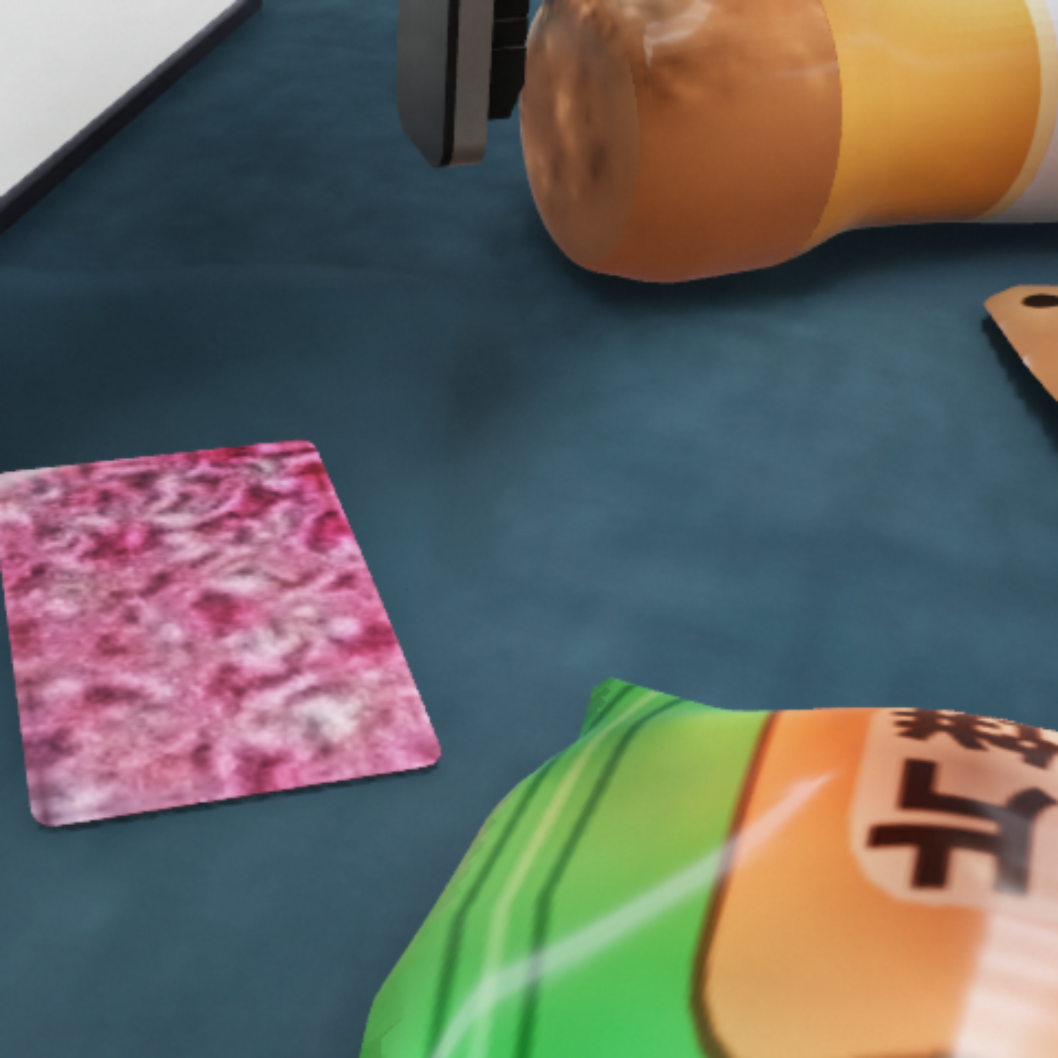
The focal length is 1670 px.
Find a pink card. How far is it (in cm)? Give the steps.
Pixel: (274, 671)
Endpoints: (11, 652), (383, 605)
Size in the image = √((383 - 11)² + (652 - 605)²) = 375 px
True size ≈ 5.6 cm
Distance from the camera = focal length × true size / size in the image = 1670 × 5.6 / 375 = 24.9 cm
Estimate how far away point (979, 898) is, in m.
0.152
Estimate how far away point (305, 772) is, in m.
0.226
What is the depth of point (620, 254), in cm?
33.2
